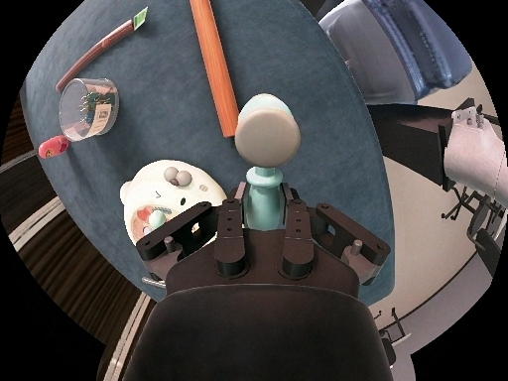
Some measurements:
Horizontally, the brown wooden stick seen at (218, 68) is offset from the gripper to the left.
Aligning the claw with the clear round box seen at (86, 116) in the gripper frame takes 9.1 inches to the left and 3.9 inches up.
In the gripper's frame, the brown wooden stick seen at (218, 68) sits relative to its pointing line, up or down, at 5.1 inches up.
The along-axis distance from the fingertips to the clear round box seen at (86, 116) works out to 0.6 inches.
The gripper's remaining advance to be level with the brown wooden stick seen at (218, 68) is 2.5 inches.
